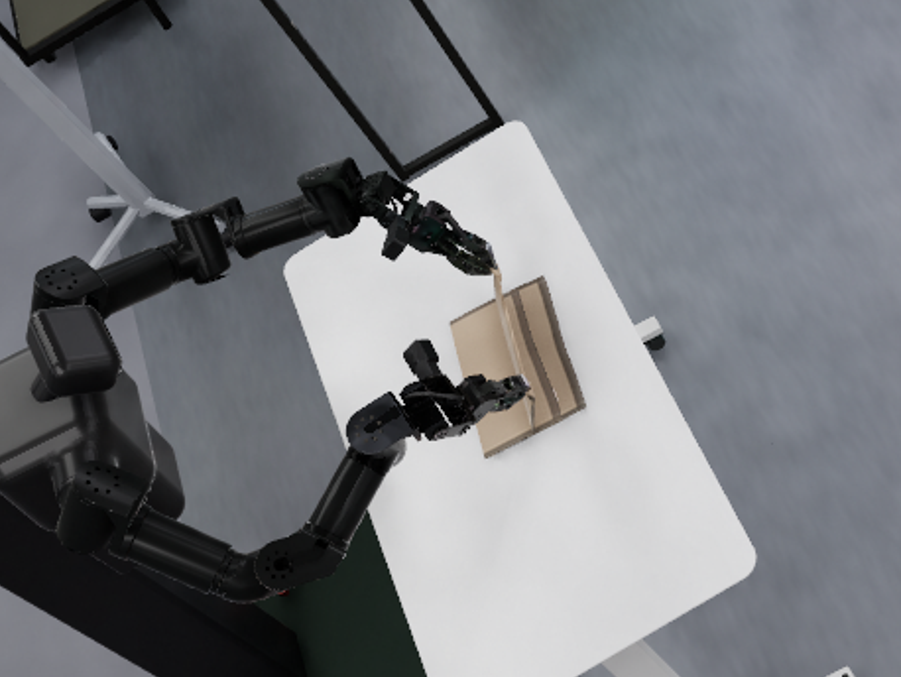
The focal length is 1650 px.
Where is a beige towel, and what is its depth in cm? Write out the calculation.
Location: (492, 337)
Opposite edges: (462, 371), (562, 339)
Apparent size = sqrt((562 - 462)^2 + (371 - 339)^2) = 105 px
Physical size ≈ 20.4 cm
Depth = focal length * physical size / apparent size = 1650 * 20.4 / 105 = 320.6 cm
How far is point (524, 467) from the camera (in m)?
2.947
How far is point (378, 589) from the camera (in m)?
3.500
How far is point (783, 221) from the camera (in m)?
4.027
